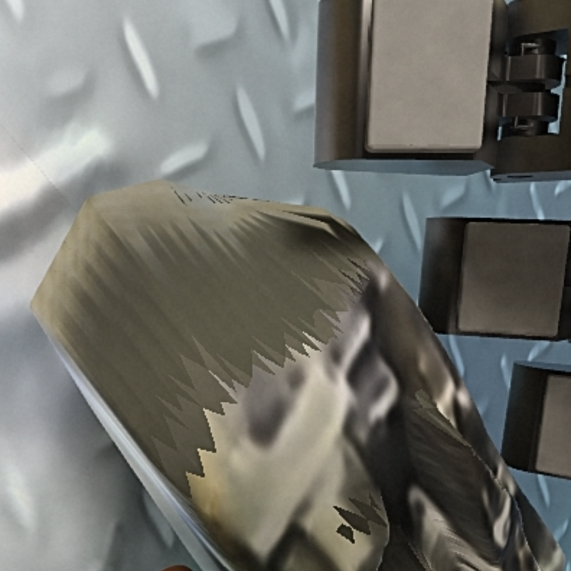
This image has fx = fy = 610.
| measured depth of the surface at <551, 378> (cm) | 16 |
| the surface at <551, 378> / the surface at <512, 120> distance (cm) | 7 |
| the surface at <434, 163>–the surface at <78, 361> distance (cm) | 8 |
